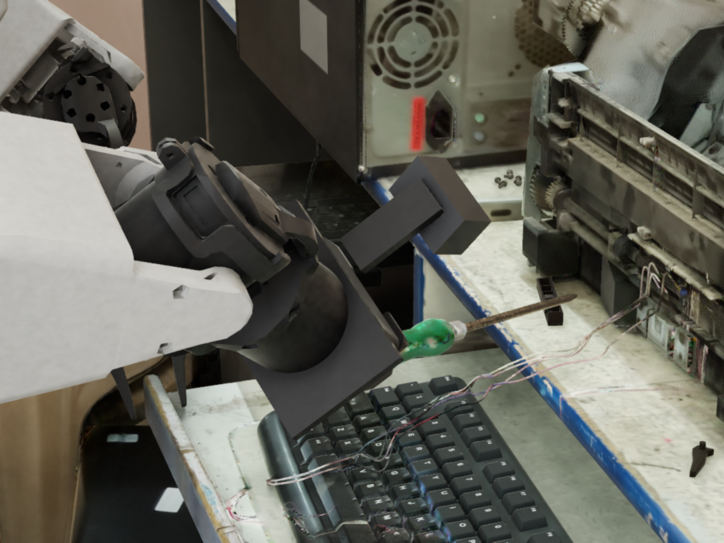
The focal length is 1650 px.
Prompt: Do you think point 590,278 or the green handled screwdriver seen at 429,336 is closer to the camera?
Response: green handled screwdriver seen at 429,336

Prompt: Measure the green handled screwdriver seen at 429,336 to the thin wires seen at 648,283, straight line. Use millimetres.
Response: 149

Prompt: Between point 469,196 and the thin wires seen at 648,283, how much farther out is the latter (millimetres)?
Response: 176

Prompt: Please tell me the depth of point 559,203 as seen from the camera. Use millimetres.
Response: 1120

